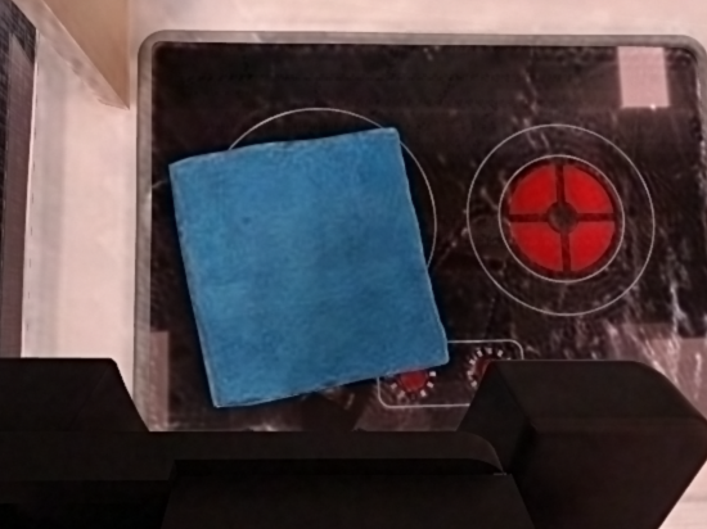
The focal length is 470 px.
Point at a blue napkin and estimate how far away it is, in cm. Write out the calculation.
Position in the image: (268, 316)
Edges: (281, 141), (332, 386)
Size in pixels = sqrt((332 - 281)^2 + (386 - 141)^2) = 250 px
Real size: about 10.9 cm
Depth = focal length * real size / size in pixels = 470 * 10.9 / 250 = 20.5 cm
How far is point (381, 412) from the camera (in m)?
0.207
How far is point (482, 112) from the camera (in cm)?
22.2
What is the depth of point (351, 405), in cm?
20.7
